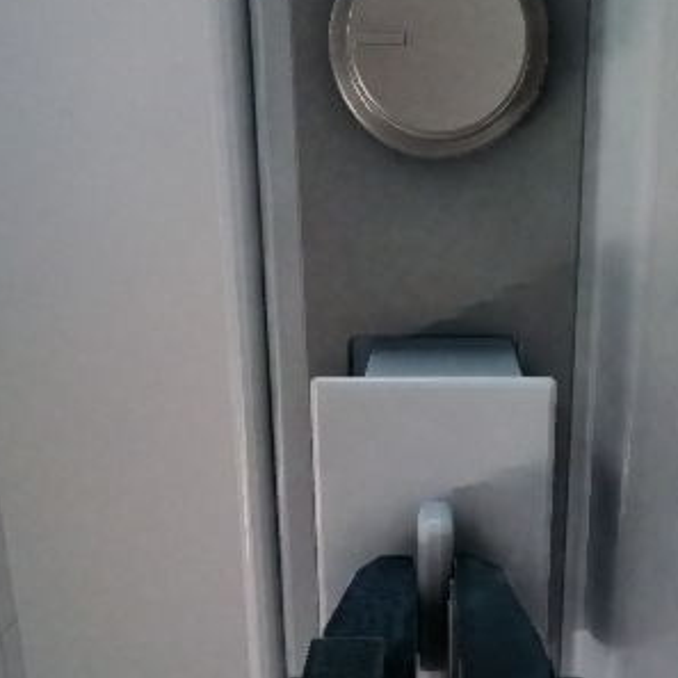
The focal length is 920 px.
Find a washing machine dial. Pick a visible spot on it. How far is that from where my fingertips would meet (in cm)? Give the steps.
Where the fingertips would meet: at (433, 607), depth ≈ 19.5 cm
Washing machine dial: at (475, 58), depth ≈ 19.3 cm
Forward = object depth - fingertip depth = 19.3 - 19.5 = -0.2 cm
Right of the fingertips ≈ 0.9 cm
Down from the fingertips ≈ -11.6 cm
Distance = sqrt(forward^2 + right^2 + down^2) = sqrt((-0.2)^2 + 0.9^2 + (-11.6)^2) = 11.6 cm
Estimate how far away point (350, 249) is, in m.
0.224
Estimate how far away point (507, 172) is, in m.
0.218
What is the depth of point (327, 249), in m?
0.224
